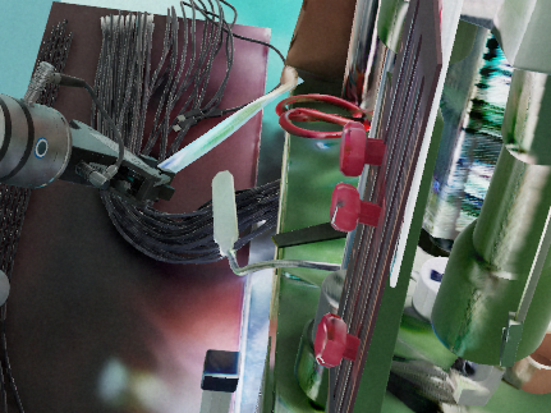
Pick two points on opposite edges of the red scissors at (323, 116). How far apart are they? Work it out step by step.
True span ~ 7.6 cm
Opposite edges: (279, 116), (368, 116)
Apparent span = 368 - 279 = 89 px
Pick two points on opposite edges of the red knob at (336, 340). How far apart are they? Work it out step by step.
True span ~ 2.6 cm
Opposite edges: (331, 366), (341, 319)
Apparent span = sqrt((341 - 331)**2 + (366 - 319)**2) = 48 px
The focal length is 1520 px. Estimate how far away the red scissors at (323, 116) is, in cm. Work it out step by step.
Distance = focal length * true span / apparent span = 1520 * 7.6 / 89 = 129.8 cm
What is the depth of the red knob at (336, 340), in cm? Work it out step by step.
Distance = focal length * true span / apparent span = 1520 * 2.6 / 48 = 82.3 cm
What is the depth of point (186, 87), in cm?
165.4
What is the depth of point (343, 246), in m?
1.172
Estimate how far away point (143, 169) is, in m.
1.075
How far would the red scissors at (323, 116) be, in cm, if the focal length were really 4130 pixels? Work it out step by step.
Distance = focal length * true span / apparent span = 4130 * 7.6 / 89 = 352.7 cm
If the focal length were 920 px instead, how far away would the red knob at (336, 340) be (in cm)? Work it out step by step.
Distance = focal length * true span / apparent span = 920 * 2.6 / 48 = 49.8 cm
